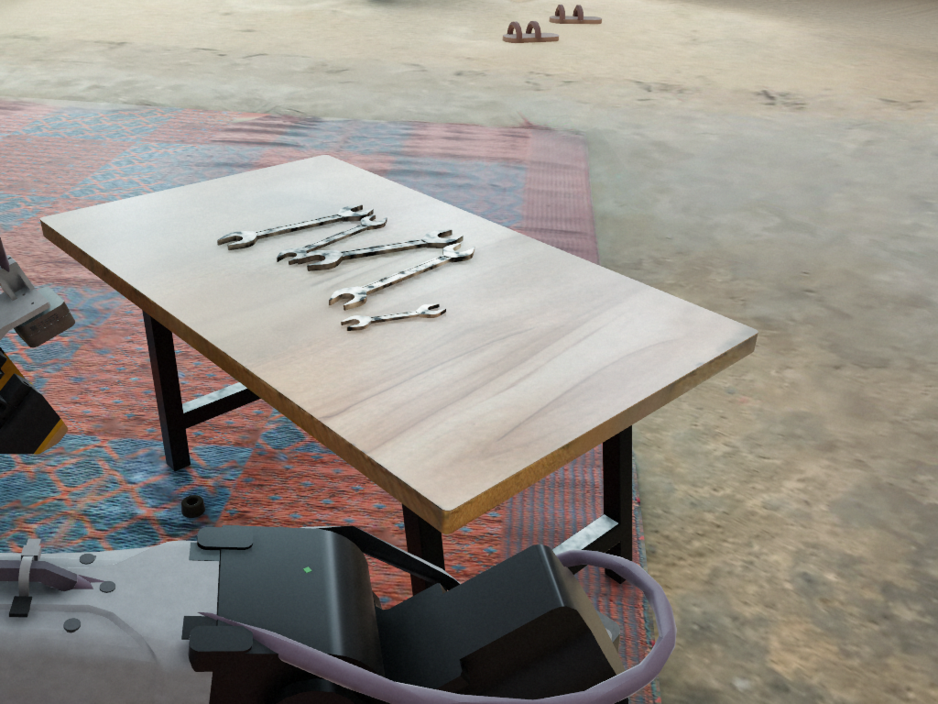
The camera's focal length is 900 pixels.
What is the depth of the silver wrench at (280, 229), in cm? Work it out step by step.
Physical size ≈ 17.6 cm
Opposite edges: (218, 244), (373, 209)
Apparent size = √((373 − 218)² + (244 − 209)²) = 159 px
Depth = focal length × physical size / apparent size = 900 × 17.6 / 159 = 99.6 cm
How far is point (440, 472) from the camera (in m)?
0.596
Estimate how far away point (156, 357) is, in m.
0.976
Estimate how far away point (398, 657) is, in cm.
36.4
